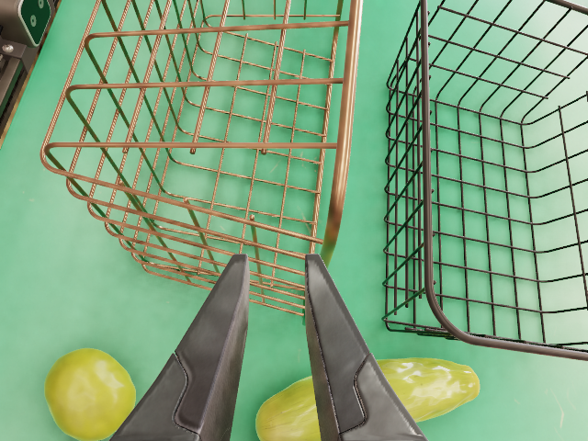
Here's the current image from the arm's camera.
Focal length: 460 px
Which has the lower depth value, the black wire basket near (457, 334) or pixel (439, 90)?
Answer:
the black wire basket near (457, 334)
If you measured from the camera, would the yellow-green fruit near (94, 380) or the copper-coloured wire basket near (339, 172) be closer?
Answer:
the copper-coloured wire basket
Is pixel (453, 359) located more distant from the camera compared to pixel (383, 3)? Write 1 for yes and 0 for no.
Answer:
0
